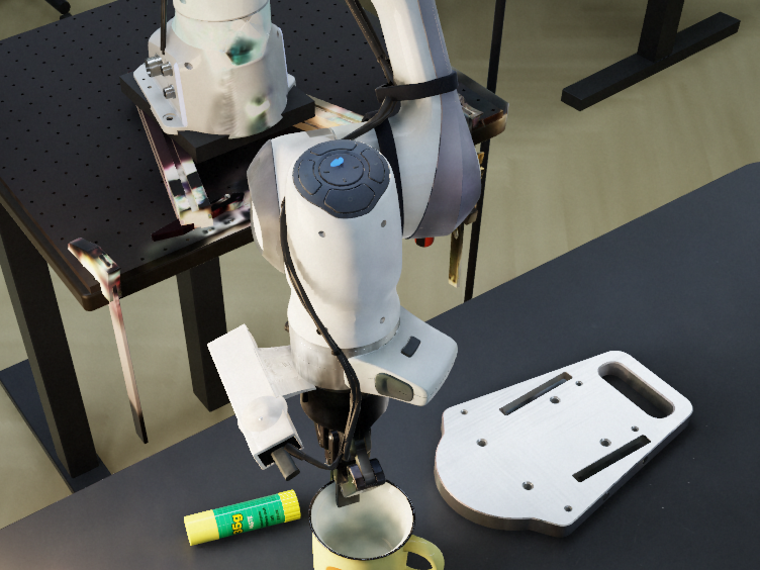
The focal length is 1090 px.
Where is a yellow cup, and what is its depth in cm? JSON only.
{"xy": [377, 563], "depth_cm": 96.3}
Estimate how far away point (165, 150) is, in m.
1.34
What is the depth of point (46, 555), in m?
1.11
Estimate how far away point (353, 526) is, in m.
1.06
